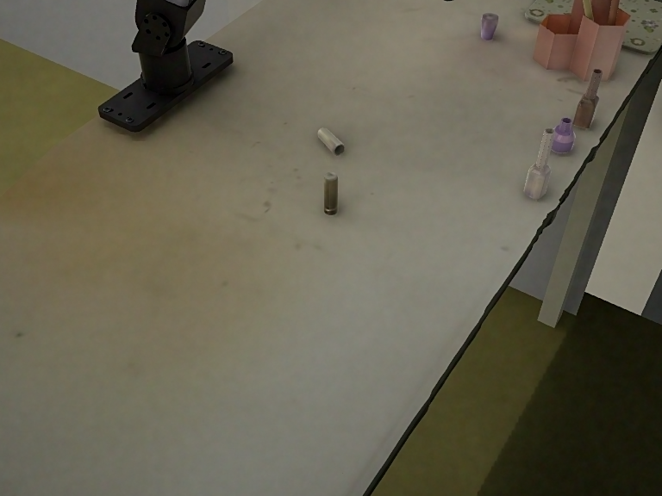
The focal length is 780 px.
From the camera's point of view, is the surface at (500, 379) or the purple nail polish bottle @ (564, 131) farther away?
The surface at (500, 379)

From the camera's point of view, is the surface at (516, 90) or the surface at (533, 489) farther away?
The surface at (533, 489)

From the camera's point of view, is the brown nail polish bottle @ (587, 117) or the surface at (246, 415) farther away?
The brown nail polish bottle @ (587, 117)

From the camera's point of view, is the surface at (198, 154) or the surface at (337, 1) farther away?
The surface at (337, 1)

